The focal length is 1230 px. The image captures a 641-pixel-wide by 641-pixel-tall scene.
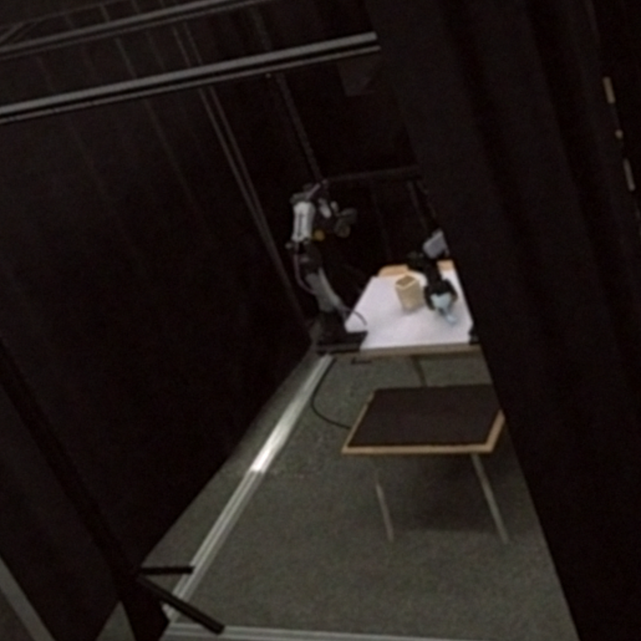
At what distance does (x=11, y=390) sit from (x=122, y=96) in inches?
51.39

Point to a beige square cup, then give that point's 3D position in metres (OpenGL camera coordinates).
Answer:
[407,286], at (0.327, 0.126, -4.625)

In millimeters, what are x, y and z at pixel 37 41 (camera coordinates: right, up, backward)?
(-892, 880, -3921)

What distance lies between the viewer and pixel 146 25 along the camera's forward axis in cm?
372.6

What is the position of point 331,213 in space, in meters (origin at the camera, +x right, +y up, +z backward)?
(0.035, 0.337, -3.895)

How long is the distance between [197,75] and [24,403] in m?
1.512

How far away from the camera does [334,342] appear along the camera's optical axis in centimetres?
463.2

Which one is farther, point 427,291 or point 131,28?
point 427,291

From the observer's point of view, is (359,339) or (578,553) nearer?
(578,553)

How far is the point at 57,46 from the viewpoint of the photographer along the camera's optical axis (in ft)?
12.755

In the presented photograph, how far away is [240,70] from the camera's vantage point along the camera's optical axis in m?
3.007

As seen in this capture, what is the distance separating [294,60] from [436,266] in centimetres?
157.7

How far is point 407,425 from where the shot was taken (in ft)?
14.659

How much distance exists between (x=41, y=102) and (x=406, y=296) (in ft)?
5.811

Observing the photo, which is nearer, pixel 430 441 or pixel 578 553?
pixel 578 553

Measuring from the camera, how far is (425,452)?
433.7 cm

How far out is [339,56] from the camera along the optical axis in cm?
288.3

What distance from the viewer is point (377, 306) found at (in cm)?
479.0

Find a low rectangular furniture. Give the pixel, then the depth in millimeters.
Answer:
(411, 413), 4518 millimeters
